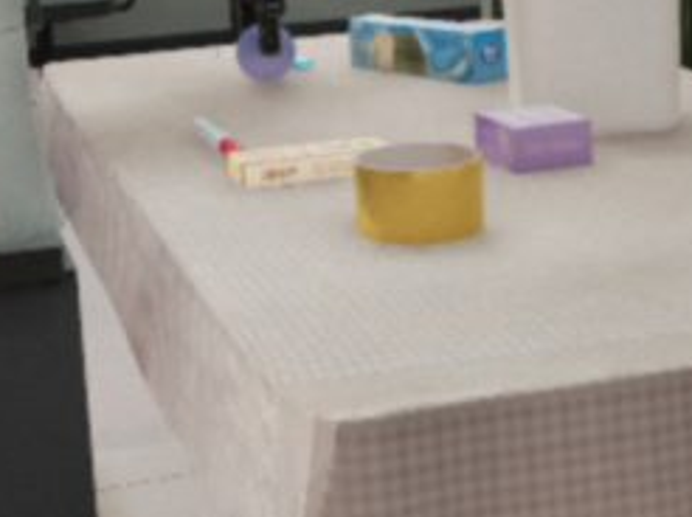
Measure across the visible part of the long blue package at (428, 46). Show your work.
Physical size ≈ 6.1 cm
Edges: (426, 78), (431, 20)
Size in pixels = √((431 − 426)² + (78 − 20)²) = 58 px
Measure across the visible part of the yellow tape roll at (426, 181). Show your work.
Physical size ≈ 8.4 cm
Edges: (355, 193), (483, 193)
Size in pixels = 483 − 355 = 128 px
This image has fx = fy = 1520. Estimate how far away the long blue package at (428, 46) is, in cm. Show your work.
Distance = focal length × physical size / size in pixels = 1520 × 6.1 / 58 = 159.9 cm
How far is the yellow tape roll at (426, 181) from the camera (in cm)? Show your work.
Distance = focal length × physical size / size in pixels = 1520 × 8.4 / 128 = 99.8 cm
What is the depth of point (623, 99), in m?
1.25
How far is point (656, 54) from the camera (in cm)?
124.6
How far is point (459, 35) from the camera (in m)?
1.53
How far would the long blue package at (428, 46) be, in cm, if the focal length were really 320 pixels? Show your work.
Distance = focal length × physical size / size in pixels = 320 × 6.1 / 58 = 33.7 cm
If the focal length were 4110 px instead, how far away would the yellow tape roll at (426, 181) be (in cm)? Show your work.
Distance = focal length × physical size / size in pixels = 4110 × 8.4 / 128 = 269.7 cm
